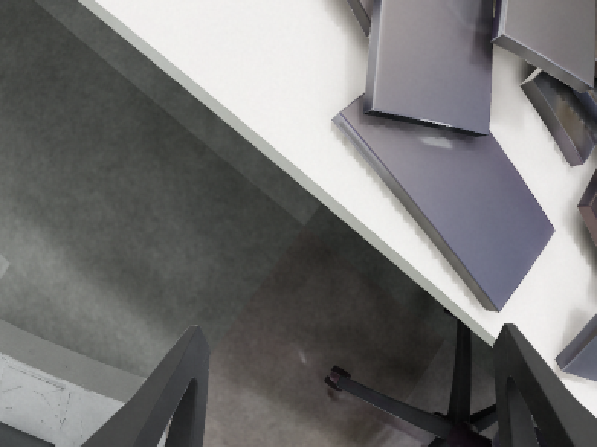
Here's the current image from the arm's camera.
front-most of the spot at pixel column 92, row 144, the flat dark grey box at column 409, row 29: the flat dark grey box at column 409, row 29
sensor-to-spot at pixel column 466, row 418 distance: 909 mm
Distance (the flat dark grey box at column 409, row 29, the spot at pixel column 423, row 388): 1025 mm
